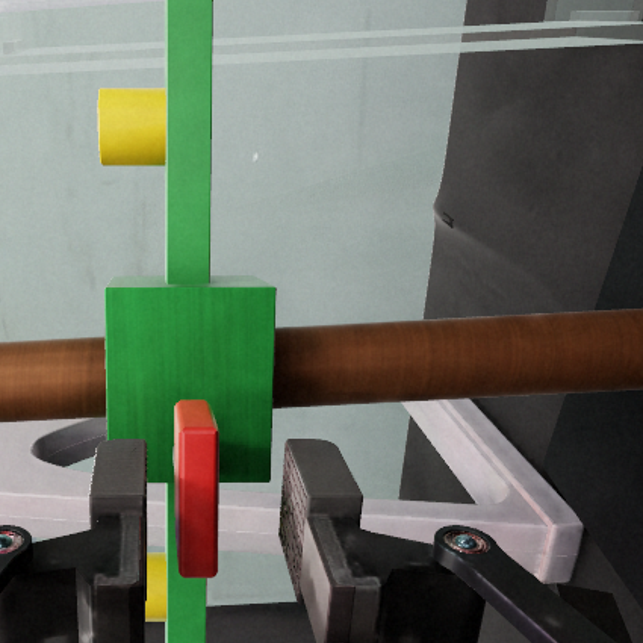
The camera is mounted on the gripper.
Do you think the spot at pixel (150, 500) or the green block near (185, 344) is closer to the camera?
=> The green block near (185, 344).
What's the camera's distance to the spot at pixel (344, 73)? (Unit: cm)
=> 64.1 cm.
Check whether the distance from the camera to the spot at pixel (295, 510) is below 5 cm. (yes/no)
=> No.
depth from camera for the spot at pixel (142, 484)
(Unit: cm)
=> 9.9 cm.
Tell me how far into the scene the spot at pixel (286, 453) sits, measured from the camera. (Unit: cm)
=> 11.5 cm.
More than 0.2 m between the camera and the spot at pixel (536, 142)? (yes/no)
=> Yes.
